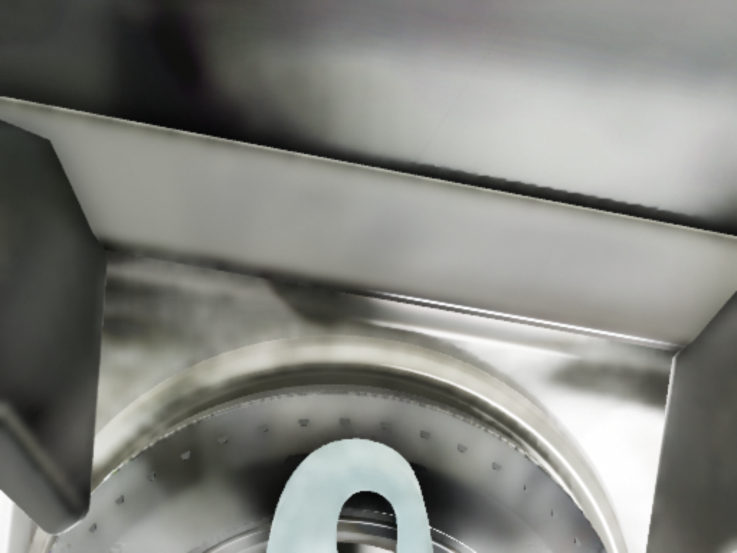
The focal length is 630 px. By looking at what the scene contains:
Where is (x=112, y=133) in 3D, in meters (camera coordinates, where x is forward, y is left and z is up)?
(0.130, 0.053, 0.030)

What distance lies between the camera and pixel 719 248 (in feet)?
0.453

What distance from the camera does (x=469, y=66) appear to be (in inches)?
5.54

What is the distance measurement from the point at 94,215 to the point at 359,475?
0.237 feet

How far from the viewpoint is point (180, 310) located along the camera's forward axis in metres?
0.143

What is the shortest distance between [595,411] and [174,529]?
0.097 m

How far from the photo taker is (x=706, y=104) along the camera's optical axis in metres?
0.144

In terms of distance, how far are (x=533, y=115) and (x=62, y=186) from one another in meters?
0.101

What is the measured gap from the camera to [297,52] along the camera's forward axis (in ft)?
0.456

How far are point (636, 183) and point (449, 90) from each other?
0.159 feet

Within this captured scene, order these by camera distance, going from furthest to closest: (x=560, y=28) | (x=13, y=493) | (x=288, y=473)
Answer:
(x=560, y=28) > (x=288, y=473) > (x=13, y=493)

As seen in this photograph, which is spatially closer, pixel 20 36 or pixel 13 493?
pixel 13 493

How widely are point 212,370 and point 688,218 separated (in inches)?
4.50

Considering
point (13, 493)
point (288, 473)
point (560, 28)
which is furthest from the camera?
point (560, 28)

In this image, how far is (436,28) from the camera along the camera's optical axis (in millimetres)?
139

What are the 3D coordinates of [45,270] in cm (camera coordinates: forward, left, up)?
(11.0, 5.7, 0.1)

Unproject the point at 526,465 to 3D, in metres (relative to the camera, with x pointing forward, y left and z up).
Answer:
(0.127, -0.032, -0.038)

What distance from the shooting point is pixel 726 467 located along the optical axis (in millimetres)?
110

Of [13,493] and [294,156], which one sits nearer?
[13,493]

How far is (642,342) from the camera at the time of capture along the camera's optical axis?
0.131m

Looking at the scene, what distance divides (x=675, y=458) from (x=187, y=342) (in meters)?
0.104

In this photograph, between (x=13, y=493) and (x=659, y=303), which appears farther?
(x=659, y=303)

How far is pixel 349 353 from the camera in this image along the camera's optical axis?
5.34 inches
